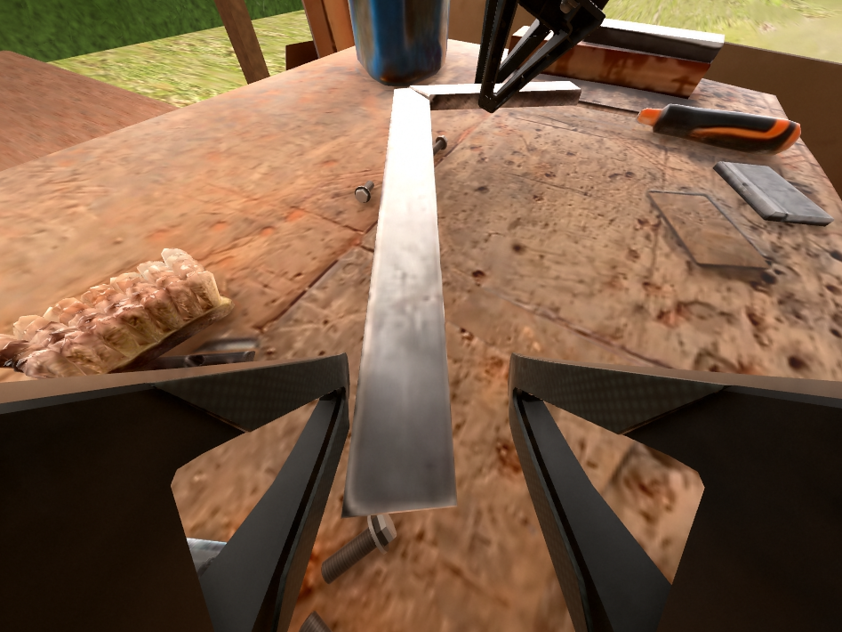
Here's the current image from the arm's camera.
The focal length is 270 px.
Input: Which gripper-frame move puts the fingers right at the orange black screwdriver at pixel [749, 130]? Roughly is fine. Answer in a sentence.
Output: Head 32 centimetres to the right, 14 centimetres up and 23 centimetres forward.
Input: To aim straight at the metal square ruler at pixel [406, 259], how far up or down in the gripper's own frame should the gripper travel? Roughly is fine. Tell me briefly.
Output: Target offset 3 centimetres up.
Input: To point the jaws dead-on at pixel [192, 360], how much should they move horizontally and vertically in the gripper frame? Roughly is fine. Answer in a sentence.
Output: The sideways and vertical offset from the gripper's axis to pixel [192, 360] is 12 centimetres to the left and 2 centimetres down.
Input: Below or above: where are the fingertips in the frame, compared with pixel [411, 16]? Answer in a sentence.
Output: In the frame, the fingertips are below pixel [411, 16].
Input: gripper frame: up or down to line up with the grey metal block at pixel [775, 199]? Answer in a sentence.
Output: To aim directly at the grey metal block at pixel [775, 199], the end effector must shift, in its own frame, up.
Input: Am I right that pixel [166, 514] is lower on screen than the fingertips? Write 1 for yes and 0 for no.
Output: 1.
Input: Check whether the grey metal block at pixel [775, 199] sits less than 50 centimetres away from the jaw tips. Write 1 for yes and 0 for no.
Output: 1
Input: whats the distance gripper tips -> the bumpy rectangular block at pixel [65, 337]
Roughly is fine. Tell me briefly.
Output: approx 15 centimetres
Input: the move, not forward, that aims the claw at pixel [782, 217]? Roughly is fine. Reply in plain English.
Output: 29 centimetres to the right and 6 centimetres up to line up with pixel [782, 217].
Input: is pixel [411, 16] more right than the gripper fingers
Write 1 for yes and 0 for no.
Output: 0
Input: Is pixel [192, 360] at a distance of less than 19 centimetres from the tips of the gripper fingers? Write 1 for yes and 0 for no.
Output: 1
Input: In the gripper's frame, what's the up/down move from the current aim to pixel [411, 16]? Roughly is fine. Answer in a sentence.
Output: Nudge it 30 centimetres up.
